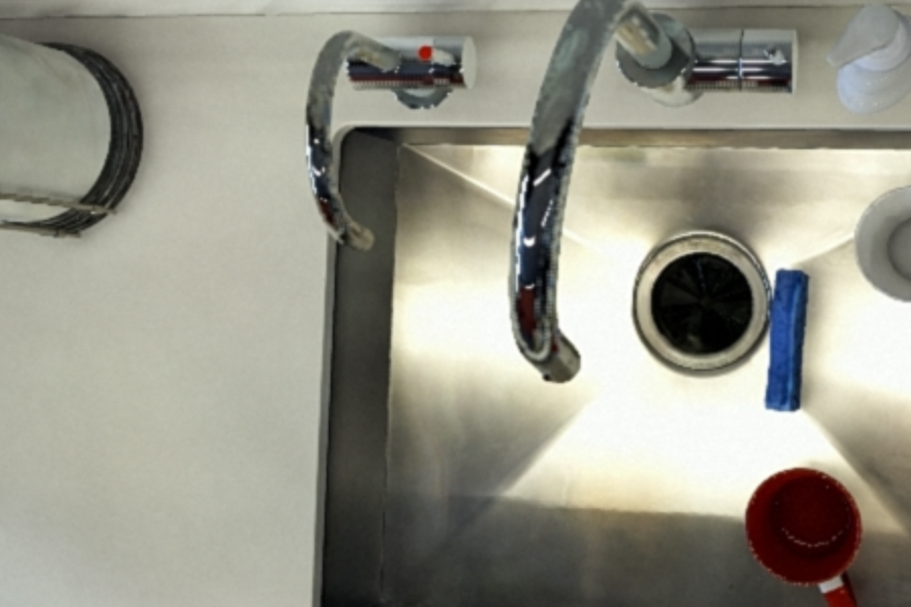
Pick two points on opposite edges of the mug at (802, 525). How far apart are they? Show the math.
True span ≈ 8.8 cm
Opposite edges: (799, 584), (806, 468)
Apparent span = sqrt((806 - 799)^2 + (584 - 468)^2) = 116 px
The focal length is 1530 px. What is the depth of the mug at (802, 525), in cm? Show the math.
Distance from the camera = focal length * true span / apparent span = 1530 * 8.8 / 116 = 116.1 cm
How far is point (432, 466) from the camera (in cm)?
137.8
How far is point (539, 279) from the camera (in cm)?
82.1
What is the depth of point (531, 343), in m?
0.856
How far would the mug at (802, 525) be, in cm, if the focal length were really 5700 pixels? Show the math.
Distance from the camera = focal length * true span / apparent span = 5700 * 8.8 / 116 = 432.4 cm
